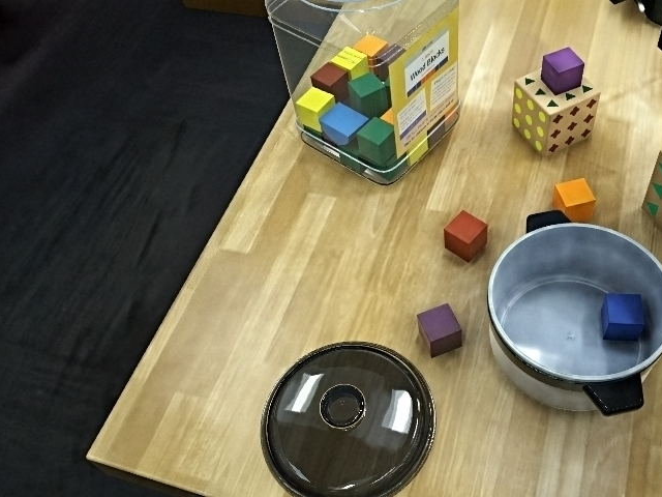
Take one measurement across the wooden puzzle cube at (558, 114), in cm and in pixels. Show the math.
True span: about 7.4 cm
Edge pixels: (513, 107), (594, 121)
Apparent span = sqrt((594 - 513)^2 + (121 - 107)^2) = 82 px
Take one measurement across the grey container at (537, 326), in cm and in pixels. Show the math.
True span: about 13.4 cm
Edge pixels: (544, 403), (610, 229)
Apparent span = sqrt((610 - 544)^2 + (403 - 229)^2) = 186 px
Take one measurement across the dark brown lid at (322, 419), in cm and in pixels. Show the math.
True span: about 12.3 cm
Edge pixels: (261, 419), (436, 419)
Apparent span = 436 - 261 = 175 px
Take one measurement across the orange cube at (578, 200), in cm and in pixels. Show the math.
True span: about 3.5 cm
Edge pixels: (553, 206), (593, 197)
Apparent span = sqrt((593 - 553)^2 + (206 - 197)^2) = 41 px
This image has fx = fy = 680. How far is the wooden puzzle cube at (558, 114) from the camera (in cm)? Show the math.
Distance = focal length * true span / apparent span = 680 * 7.4 / 82 = 61.4 cm
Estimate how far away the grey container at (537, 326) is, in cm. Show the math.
Distance = focal length * true span / apparent span = 680 * 13.4 / 186 = 49.0 cm
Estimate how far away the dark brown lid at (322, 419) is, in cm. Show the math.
Distance = focal length * true span / apparent span = 680 * 12.3 / 175 = 47.8 cm
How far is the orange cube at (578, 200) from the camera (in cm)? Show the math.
Distance = focal length * true span / apparent span = 680 * 3.5 / 41 = 58.0 cm
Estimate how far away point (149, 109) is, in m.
1.83
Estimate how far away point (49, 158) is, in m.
1.75
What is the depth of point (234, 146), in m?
1.72
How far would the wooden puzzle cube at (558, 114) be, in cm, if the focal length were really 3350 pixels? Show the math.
Distance = focal length * true span / apparent span = 3350 * 7.4 / 82 = 302.3 cm
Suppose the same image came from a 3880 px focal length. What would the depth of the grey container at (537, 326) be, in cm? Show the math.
Distance = focal length * true span / apparent span = 3880 * 13.4 / 186 = 279.5 cm
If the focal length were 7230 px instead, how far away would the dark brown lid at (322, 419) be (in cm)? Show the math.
Distance = focal length * true span / apparent span = 7230 * 12.3 / 175 = 508.2 cm
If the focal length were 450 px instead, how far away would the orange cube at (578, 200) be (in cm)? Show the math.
Distance = focal length * true span / apparent span = 450 * 3.5 / 41 = 38.4 cm
